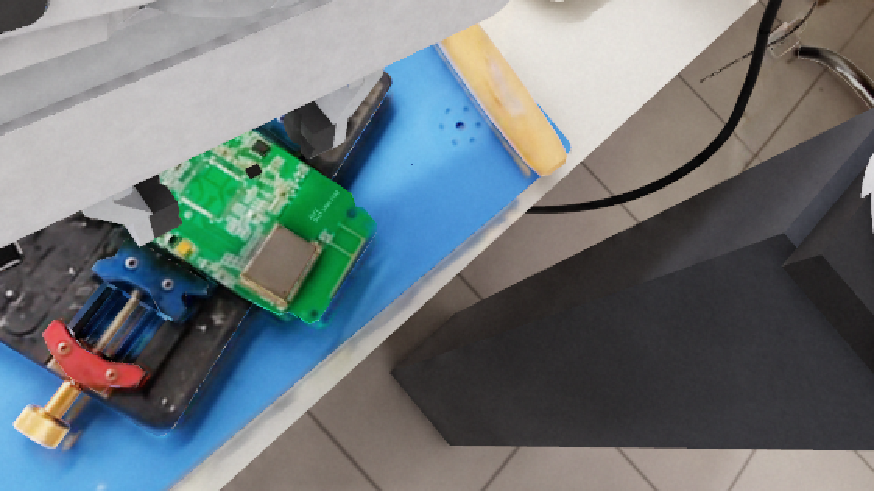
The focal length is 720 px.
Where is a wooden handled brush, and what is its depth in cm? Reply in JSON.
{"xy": [496, 69], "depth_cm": 30.6}
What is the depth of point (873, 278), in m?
0.336
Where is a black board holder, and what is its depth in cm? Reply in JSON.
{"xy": [50, 293], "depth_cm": 24.0}
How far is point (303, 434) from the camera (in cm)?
102.3
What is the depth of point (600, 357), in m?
0.574
